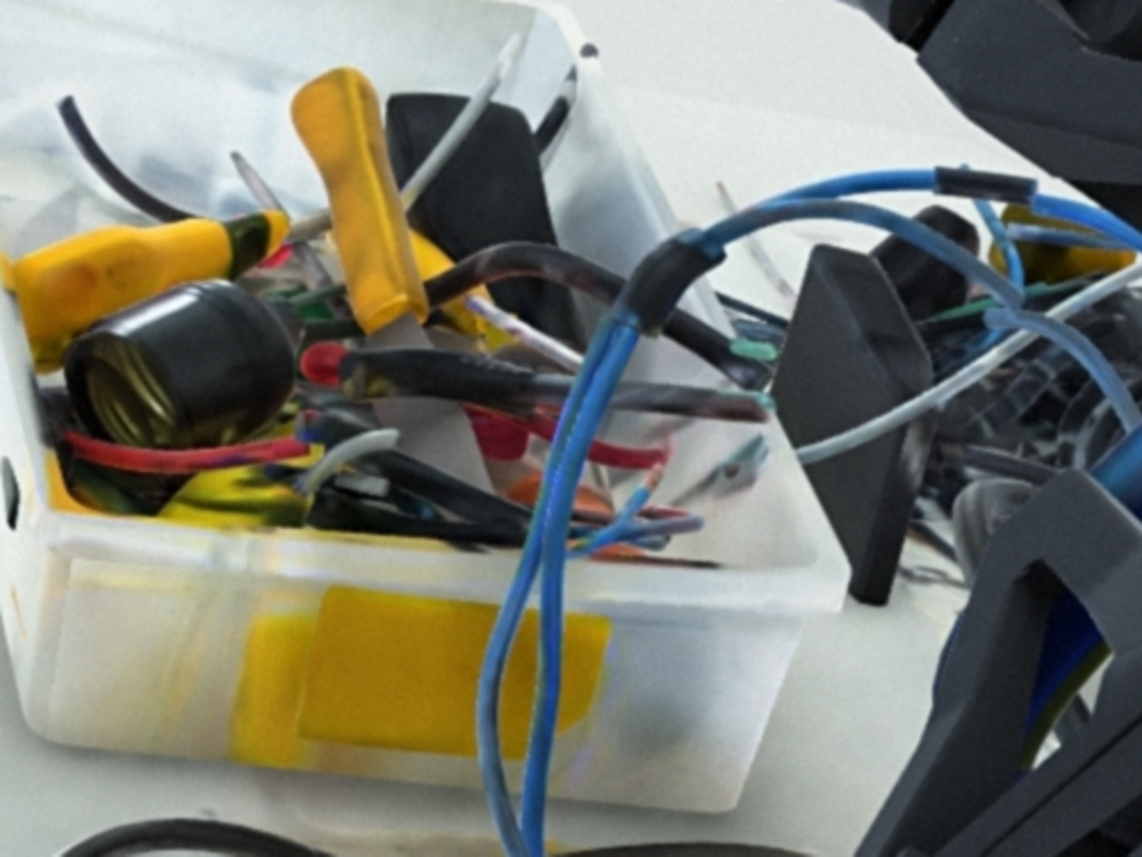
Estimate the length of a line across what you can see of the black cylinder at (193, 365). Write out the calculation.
Physical span ≈ 4.7 cm
Opposite edges: (64, 365), (296, 365)
Span in pixels = 296 - 64 = 232 px
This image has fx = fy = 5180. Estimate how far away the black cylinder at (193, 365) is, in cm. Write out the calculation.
Distance = focal length × physical span / span in pixels = 5180 × 4.7 / 232 = 104.9 cm
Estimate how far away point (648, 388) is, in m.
0.996
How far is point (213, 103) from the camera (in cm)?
117.3
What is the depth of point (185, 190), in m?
1.168
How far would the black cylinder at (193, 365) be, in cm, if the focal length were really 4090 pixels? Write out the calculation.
Distance = focal length × physical span / span in pixels = 4090 × 4.7 / 232 = 82.9 cm
